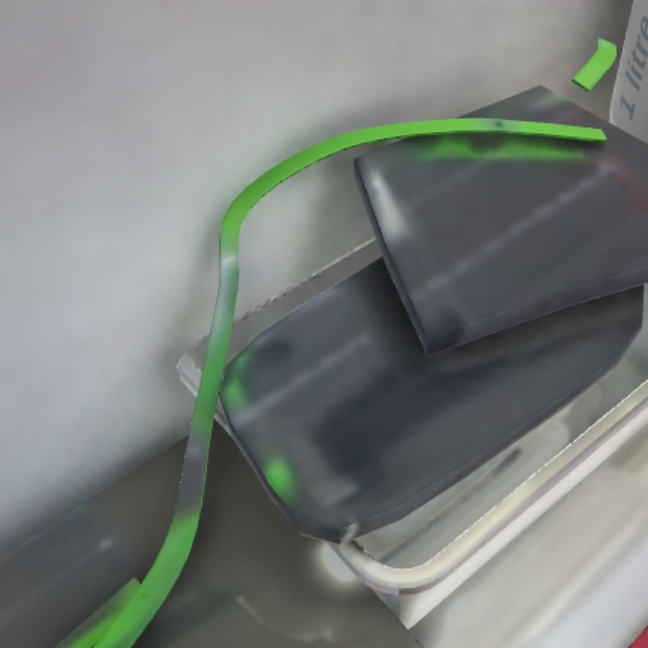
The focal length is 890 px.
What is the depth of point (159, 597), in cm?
23.5
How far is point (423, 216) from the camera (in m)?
0.25
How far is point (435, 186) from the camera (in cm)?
25.4
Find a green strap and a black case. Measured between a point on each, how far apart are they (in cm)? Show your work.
Green strap: at (125, 606), depth ≈ 23.3 cm
Black case: at (392, 390), depth ≈ 24.5 cm
Difference in the image plane ≈ 8.9 cm
Depth difference = 24.5 - 23.3 = 1.2 cm
Distance = √(difference in the image plane² + depth difference²) = √(8.9² + 1.2²) = 9.0 cm
